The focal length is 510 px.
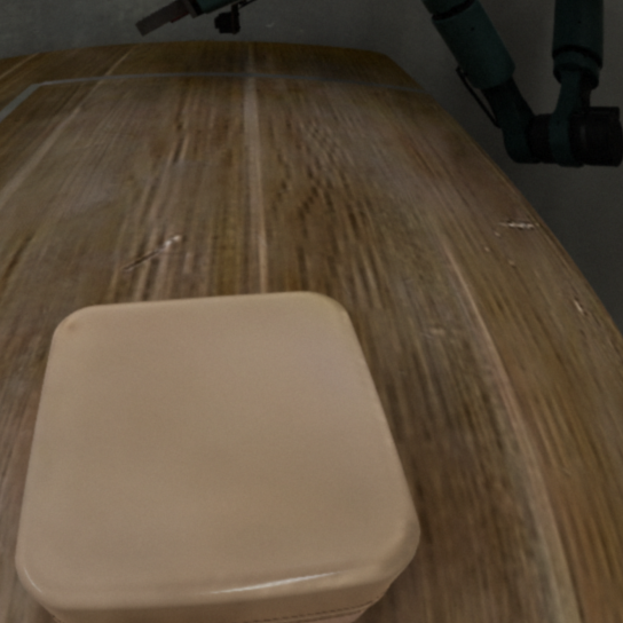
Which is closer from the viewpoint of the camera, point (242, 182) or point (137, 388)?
point (137, 388)

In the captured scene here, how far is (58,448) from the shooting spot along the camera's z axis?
0.108m

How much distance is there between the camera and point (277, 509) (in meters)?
0.106

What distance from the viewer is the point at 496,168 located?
41.4 centimetres

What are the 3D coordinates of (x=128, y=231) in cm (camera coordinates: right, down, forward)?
(-10.1, -4.7, 27.1)

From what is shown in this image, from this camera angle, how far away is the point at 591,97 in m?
0.806

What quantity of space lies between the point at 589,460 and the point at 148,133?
1.249ft

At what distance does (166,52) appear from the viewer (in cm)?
63.5

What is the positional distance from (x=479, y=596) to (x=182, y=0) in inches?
20.97

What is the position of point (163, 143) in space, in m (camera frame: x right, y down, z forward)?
(-0.111, -0.134, 0.371)

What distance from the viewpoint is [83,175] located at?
1.056ft

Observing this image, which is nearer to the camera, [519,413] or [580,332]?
[519,413]

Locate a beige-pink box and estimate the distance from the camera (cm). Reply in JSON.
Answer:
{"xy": [230, 442], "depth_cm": 11.7}

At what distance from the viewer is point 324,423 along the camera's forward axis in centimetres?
12.6

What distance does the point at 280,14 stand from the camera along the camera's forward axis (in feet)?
2.294

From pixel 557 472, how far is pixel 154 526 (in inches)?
6.40

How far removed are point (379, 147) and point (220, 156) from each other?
0.439ft

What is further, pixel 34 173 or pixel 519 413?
pixel 34 173
